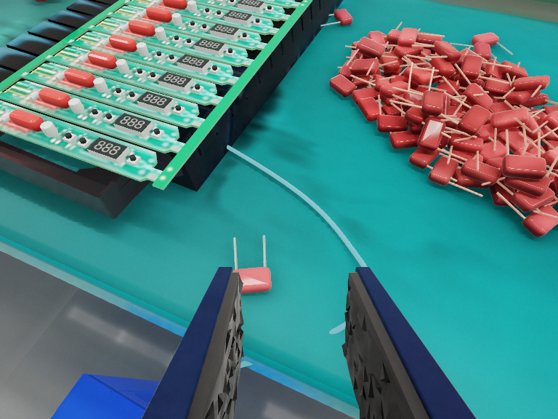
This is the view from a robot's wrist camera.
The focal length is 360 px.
What distance separates the red capacitor near column 259, row 280 from the camera?
[A] 6 inches
[B] 18 inches
[C] 3 inches
[D] 10 inches
A
Please tell me the depth of pixel column 365, row 397 as seen from the camera.
[A] 5 inches
[B] 9 inches
[C] 3 inches
C
Pixel column 83, row 105 to pixel column 365, row 397, how far?
[A] 7 inches
[B] 2 inches
[C] 3 inches
A
Tell me the distance between the red capacitor near column 259, row 280 and pixel column 176, row 129.
[A] 1 inch
[B] 2 inches
[C] 3 inches
C
